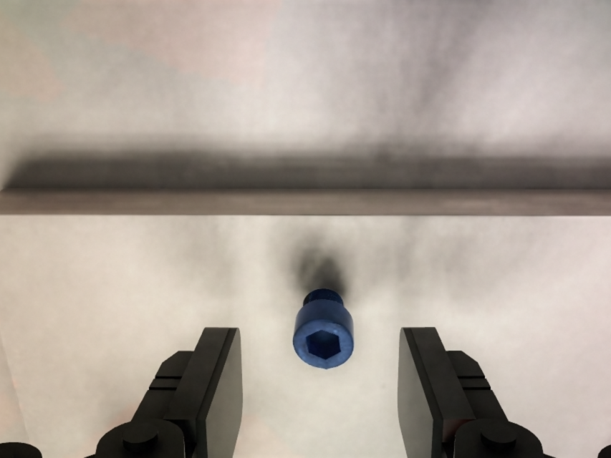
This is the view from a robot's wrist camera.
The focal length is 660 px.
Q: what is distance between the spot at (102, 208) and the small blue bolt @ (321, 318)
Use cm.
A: 5.3 cm
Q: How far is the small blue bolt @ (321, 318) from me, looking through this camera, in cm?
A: 13.4 cm
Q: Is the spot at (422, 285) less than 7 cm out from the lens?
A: no
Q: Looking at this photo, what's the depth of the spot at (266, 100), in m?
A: 0.142 m
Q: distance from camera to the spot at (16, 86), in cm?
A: 14.2 cm
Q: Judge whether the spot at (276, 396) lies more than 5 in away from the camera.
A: yes
